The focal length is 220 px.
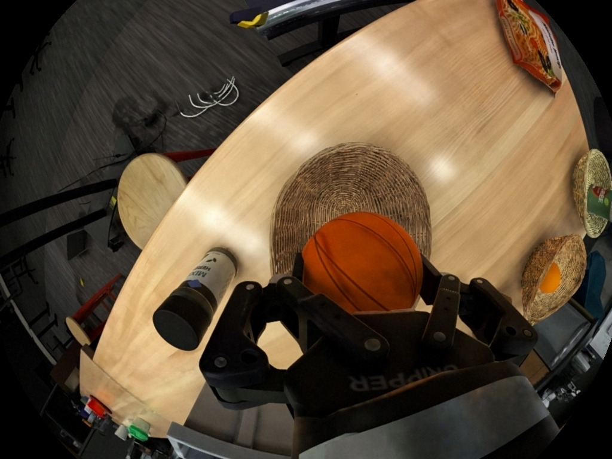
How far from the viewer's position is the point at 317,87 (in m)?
0.199

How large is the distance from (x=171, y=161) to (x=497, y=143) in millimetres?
715

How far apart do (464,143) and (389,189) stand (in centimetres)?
12.7

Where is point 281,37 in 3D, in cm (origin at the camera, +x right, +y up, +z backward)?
(-13.8, 109.0, -94.0)

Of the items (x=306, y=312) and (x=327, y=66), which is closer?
(x=306, y=312)

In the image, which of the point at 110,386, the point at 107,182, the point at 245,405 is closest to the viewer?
the point at 245,405

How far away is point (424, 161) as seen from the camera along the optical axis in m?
0.219

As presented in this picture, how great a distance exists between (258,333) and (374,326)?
58mm

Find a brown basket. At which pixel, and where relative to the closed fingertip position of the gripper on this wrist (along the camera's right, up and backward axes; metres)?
(550, 248), offset (0.336, -0.008, -0.028)

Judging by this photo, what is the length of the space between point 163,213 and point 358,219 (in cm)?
63.3

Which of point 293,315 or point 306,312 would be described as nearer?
point 306,312

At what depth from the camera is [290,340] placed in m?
0.307

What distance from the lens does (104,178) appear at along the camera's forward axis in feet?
3.292

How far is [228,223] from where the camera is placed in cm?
25.1

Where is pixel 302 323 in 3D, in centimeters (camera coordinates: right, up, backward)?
(-0.1, -4.1, -9.1)

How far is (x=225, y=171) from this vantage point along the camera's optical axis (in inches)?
9.11

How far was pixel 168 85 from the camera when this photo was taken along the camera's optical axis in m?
1.032

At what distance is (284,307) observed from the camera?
108 mm

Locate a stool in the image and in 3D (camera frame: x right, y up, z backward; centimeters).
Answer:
(73, 320), at (-168.6, -66.2, -88.9)
